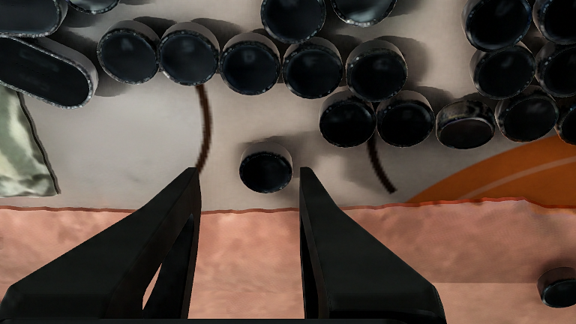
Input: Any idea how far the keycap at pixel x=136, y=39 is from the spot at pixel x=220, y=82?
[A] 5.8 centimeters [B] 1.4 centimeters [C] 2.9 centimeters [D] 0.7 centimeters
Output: C
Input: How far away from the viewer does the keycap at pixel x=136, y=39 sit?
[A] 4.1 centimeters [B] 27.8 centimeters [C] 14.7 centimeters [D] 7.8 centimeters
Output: C
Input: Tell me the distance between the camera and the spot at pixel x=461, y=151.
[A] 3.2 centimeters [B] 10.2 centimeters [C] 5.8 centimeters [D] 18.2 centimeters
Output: D
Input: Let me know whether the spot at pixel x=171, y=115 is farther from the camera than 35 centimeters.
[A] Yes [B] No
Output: B
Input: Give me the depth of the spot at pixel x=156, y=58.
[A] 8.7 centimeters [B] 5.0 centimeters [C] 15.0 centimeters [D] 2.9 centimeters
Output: C
